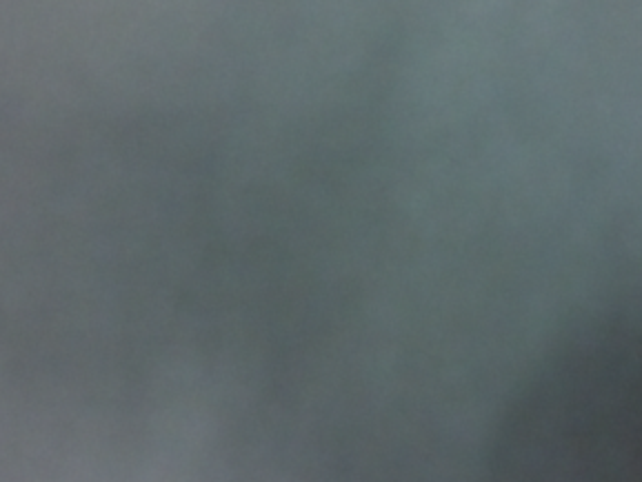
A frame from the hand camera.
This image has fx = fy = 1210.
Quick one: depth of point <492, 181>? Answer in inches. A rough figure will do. 9 inches
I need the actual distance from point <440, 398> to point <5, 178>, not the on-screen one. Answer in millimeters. 93 millimeters
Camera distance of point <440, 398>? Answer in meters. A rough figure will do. 0.24 meters
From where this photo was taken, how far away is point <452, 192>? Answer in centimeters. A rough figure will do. 24 centimeters
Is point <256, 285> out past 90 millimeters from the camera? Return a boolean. True
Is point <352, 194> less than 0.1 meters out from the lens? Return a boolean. False
